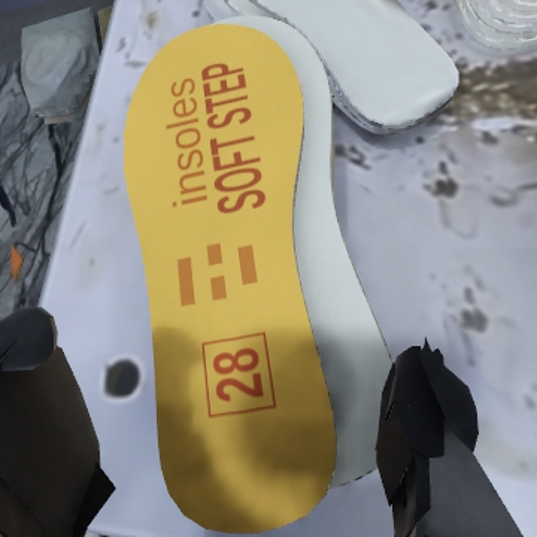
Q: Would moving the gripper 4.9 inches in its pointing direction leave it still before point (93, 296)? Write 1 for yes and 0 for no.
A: 0
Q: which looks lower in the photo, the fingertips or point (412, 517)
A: point (412, 517)
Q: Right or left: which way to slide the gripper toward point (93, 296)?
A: left
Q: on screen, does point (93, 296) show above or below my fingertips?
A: above
